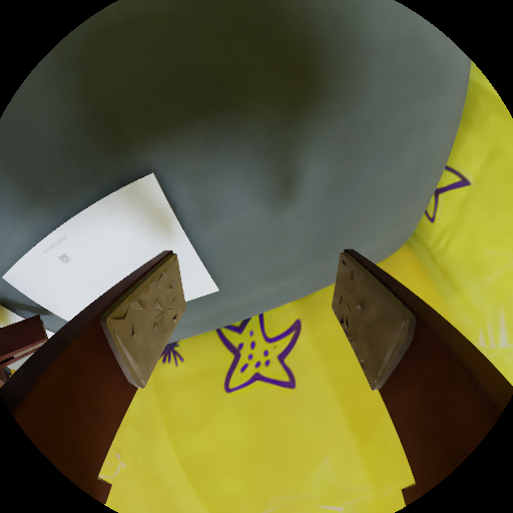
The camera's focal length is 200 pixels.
* **pixel 316,277 along-axis offset from the gripper tips (cm):** 10.8
* **pixel 108,270 along-axis offset from the gripper tips (cm):** 2.1
* **pixel 283,267 along-axis offset from the gripper tips (cm):** 7.8
* **pixel 316,277 L/R of the fingertips:** right
* **pixel 283,267 lateral displacement from the jaws (cm; count right as positive):** 1.8
